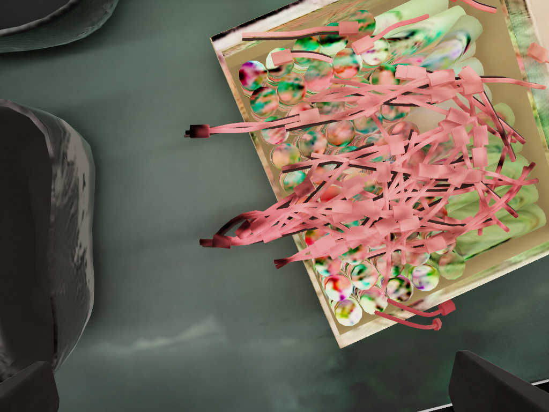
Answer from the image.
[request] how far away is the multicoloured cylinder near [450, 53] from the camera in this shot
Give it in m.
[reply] 0.211 meters.
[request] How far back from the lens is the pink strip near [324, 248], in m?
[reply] 0.194 meters.
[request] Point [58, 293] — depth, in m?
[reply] 0.200 meters.
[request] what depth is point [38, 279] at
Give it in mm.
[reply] 256 millimeters.
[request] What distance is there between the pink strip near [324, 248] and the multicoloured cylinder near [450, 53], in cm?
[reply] 11.6 centimeters.
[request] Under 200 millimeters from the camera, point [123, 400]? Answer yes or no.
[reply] No.
